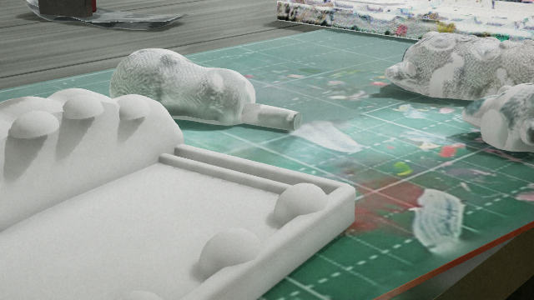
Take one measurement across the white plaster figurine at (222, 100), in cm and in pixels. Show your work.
True size: about 10.3 cm
Endpoints: (116, 67), (301, 126)
Apparent size = sqrt((301 - 116)^2 + (126 - 67)^2) = 194 px
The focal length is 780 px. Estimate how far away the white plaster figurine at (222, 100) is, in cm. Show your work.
Distance = focal length * true size / apparent size = 780 * 10.3 / 194 = 41.4 cm
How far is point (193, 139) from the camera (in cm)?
38.0
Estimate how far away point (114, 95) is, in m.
0.413
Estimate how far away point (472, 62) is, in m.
0.433
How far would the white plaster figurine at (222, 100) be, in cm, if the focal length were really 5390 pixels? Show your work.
Distance = focal length * true size / apparent size = 5390 * 10.3 / 194 = 286.2 cm
